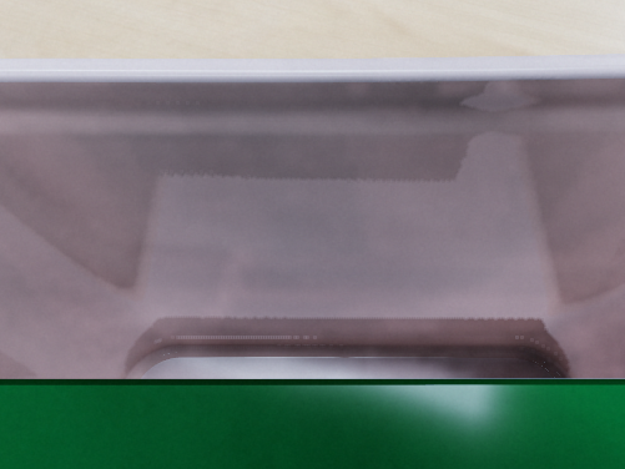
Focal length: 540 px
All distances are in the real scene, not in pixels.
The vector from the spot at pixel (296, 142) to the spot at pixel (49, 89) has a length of 1.2 inches.
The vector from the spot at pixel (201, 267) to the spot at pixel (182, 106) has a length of 2.0 inches.
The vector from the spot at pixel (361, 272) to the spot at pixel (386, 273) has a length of 0.2 inches.
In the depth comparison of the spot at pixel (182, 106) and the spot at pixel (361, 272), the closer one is the spot at pixel (182, 106).
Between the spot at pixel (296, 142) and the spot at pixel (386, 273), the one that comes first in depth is the spot at pixel (296, 142).
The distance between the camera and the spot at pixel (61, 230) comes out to 3.9 inches.
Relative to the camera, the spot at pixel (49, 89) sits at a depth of 2.7 inches.
